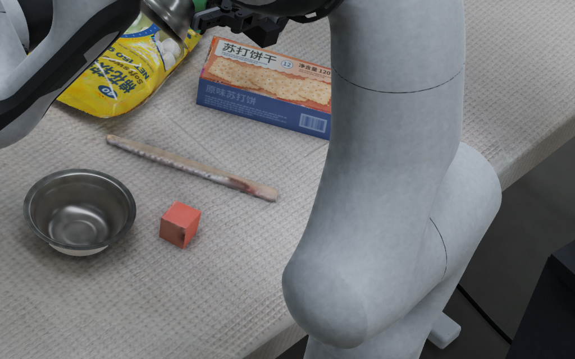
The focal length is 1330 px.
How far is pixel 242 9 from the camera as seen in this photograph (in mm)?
1560

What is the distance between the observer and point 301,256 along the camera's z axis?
1133mm

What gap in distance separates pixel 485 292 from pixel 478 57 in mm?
769

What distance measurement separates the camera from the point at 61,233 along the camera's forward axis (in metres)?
1.618

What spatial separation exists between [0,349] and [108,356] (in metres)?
0.119

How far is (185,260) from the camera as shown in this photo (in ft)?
5.307

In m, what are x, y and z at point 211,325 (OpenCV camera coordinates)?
(-0.088, 0.170, 1.554)

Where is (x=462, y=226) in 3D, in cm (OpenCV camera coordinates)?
(15.6, 4.2, 118.9)

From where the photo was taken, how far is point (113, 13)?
3.681 feet

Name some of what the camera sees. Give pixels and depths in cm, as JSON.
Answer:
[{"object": "wooden stick", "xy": [145, 149], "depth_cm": 172.2}, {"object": "steel bowl", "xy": [90, 223], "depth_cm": 163.5}, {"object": "red orange cube", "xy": [175, 218], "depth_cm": 161.6}]

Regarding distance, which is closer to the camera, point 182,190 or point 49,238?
point 49,238

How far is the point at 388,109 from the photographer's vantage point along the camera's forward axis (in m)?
1.059

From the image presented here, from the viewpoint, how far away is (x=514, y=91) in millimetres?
1934

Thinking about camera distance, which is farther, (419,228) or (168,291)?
(168,291)

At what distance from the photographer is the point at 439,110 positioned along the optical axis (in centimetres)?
107.0

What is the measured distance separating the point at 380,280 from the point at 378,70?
0.186 m

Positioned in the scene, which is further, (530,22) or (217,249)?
(530,22)

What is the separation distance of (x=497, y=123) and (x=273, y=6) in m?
0.945
